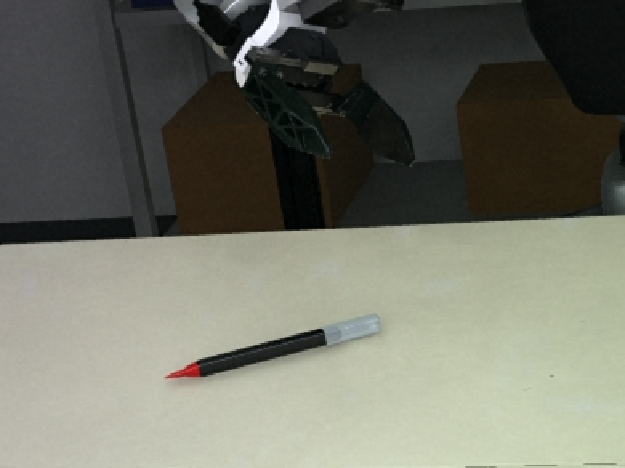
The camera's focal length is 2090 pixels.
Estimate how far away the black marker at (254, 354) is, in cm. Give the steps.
Real size ~ 10.8 cm
Edges: (165, 377), (325, 336)
Size in the image = sqrt((325 - 165)**2 + (377 - 336)**2) = 165 px
Distance from the camera = focal length * real size / size in the image = 2090 * 10.8 / 165 = 136.8 cm
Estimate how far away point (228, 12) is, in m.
1.413
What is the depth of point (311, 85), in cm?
141.3
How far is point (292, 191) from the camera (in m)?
2.457
